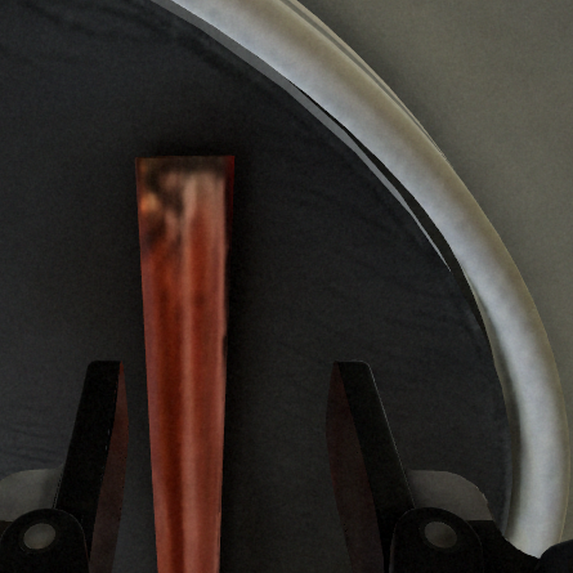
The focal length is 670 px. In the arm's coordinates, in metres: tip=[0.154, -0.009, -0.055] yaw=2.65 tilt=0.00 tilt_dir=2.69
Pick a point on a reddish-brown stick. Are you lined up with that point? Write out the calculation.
Reddish-brown stick: pixel (182, 205)
Spot straight below the gripper: (221, 307)
Gap right in the image ~ -0.009 m
Gap up in the image ~ 0.027 m
Image right, in the arm's axes = (cos(yaw), sin(yaw)) = (cos(2.65), sin(2.65)) = (-0.882, 0.472)
Image up, in the arm's axes = (-sin(yaw), cos(yaw)) = (-0.472, -0.882)
Move = gap right * image right + gap up * image up = -0.009 * (-0.882, 0.472) + 0.027 * (-0.472, -0.882) = (-0.005, -0.028) m
Target = tip + move = (0.154, -0.009) + (-0.005, -0.028) = (0.149, -0.037) m
Length of the move = sqrt((-0.005)**2 + (-0.028)**2) = 0.028 m
Lined up (within 0.02 m)? 0.028 >= 0.02, so no
